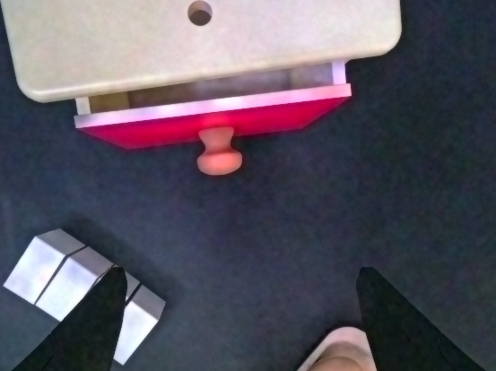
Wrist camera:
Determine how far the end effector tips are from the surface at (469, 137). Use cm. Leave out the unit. 22.2
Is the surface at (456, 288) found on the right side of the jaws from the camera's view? yes
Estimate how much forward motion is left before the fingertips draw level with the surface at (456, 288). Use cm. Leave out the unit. 8.7
